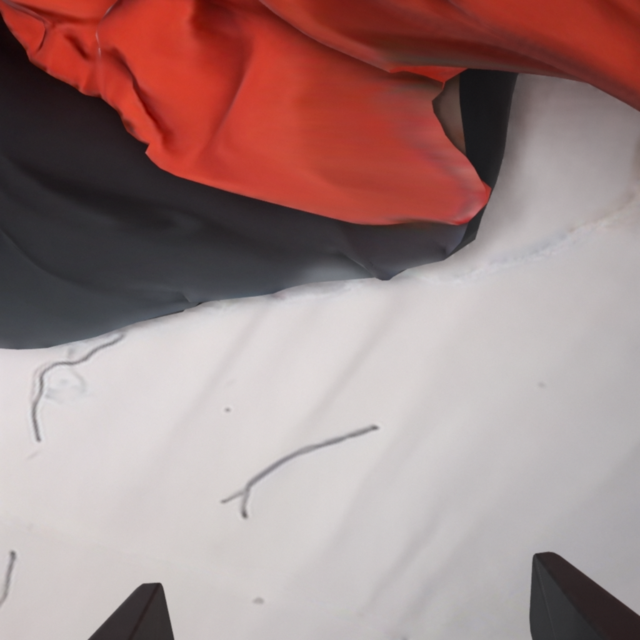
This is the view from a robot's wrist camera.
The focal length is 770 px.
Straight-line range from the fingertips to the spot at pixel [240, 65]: 96 mm.
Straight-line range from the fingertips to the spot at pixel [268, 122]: 84 mm.
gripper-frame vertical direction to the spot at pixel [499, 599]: Down.
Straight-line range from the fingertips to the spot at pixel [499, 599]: 134 mm.
